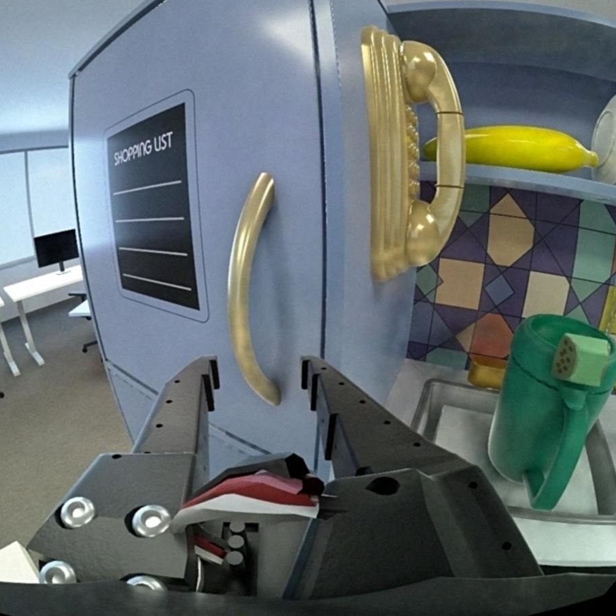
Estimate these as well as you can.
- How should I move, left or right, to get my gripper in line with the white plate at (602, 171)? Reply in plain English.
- Compared with the jaws, the white plate at (602, 171) is off to the right.
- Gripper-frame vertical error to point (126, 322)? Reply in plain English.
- The up/down move of the end effector in its own frame that lines it up with point (126, 322) is 5.0 centimetres down.
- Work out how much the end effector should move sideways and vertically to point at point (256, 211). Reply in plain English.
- The in-plane displacement between the gripper axis and point (256, 211) amounts to 0.2 centimetres to the left and 4.8 centimetres up.
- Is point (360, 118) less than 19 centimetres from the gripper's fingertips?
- yes
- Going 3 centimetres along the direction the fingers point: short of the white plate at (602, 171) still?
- yes
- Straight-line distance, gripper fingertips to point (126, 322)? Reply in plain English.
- Point (126, 322) sits 19.3 centimetres from the gripper's fingertips.
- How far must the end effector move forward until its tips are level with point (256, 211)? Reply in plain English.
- Ignoring sideways offset, point (256, 211) is ahead of the fingertips along the tool axis by 4.0 centimetres.
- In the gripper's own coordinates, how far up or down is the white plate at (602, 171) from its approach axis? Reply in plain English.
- For the arm to point straight at the white plate at (602, 171), its up/down shift in the gripper's own frame is 10.4 centimetres up.
